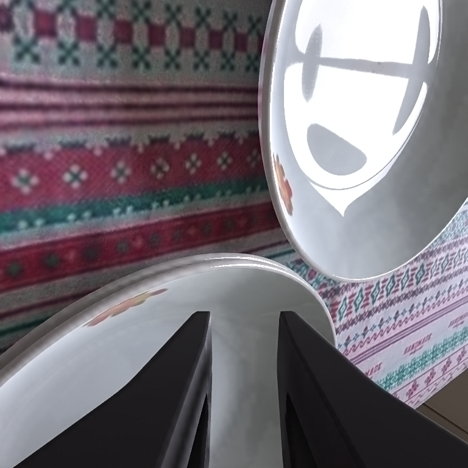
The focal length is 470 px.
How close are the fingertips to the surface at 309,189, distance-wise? Roughly 4.8 inches.
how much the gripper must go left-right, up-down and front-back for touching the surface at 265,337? The move is 0.5 inches right, 2.9 inches down and 3.5 inches forward.
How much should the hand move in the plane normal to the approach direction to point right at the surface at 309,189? To center the surface at 309,189 on the tool axis, the gripper moves 1.2 inches right and 0.7 inches down.
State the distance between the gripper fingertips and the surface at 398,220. Something like 6.7 inches.
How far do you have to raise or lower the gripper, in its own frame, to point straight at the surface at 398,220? The gripper's vertical error to the surface at 398,220, expressed in its own frame, is 1.7 inches down.
